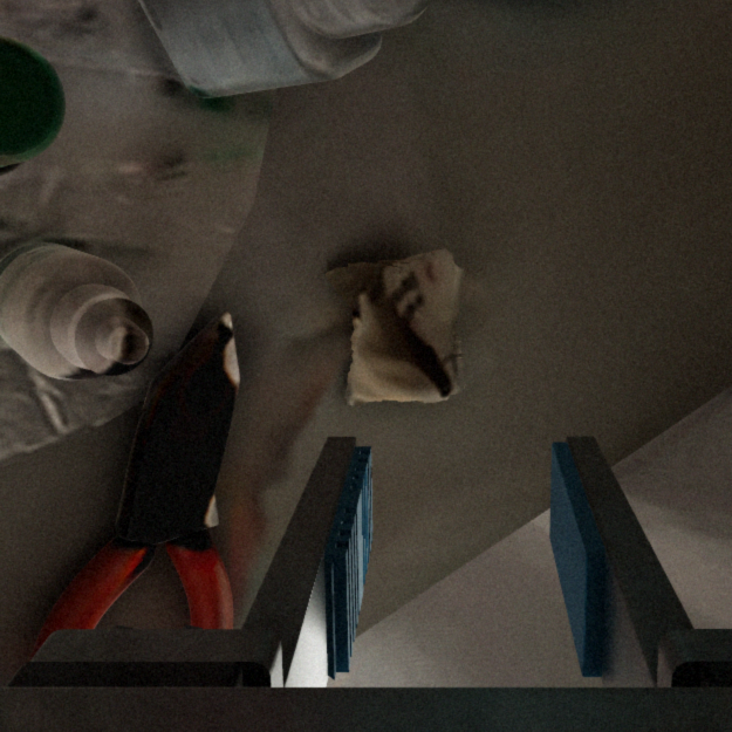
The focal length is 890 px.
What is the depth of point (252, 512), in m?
0.24
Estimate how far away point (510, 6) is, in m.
0.28
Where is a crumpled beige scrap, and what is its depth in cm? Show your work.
Position in the image: (402, 351)
Opposite edges: (392, 260), (414, 400)
Size in the image = √((414 − 392)² + (400 − 260)²) = 142 px
True size ≈ 4.0 cm
Distance from the camera = focal length × true size ÷ size in the image = 890 × 4.0 ÷ 142 = 25.1 cm
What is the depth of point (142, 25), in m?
0.21
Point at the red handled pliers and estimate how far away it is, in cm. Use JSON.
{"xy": [192, 401], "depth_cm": 21.8}
